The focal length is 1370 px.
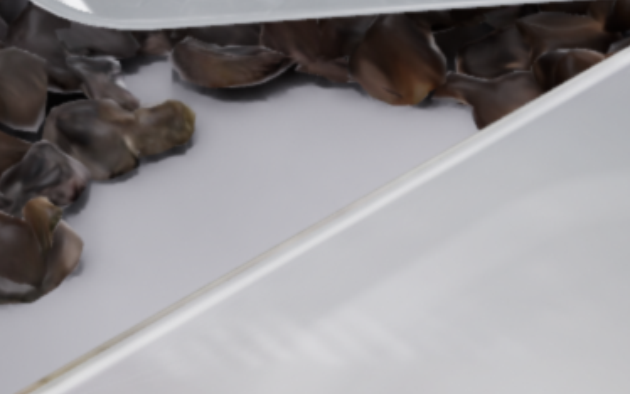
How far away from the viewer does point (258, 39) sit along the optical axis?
0.54 metres

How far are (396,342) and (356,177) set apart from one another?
7.95 inches

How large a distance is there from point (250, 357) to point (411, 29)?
25.4cm

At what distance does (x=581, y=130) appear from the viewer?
35.0cm

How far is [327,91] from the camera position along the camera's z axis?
20.94 inches

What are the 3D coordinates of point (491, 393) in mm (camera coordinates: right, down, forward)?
(37, 41, 286)

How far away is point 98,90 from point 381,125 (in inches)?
4.21

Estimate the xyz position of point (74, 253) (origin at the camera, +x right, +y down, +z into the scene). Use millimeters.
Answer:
(-80, 19, 458)

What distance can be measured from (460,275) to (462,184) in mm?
31

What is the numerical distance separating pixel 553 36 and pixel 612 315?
24.3 cm

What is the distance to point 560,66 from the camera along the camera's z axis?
503 millimetres

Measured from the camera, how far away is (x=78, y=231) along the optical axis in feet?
1.56

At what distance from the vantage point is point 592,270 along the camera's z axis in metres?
0.31

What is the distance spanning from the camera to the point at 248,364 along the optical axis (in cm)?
29.2

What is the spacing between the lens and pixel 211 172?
0.50m

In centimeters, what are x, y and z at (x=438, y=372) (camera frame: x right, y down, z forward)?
(2.6, 3.8, 29.0)

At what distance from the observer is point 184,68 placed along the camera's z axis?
20.82 inches
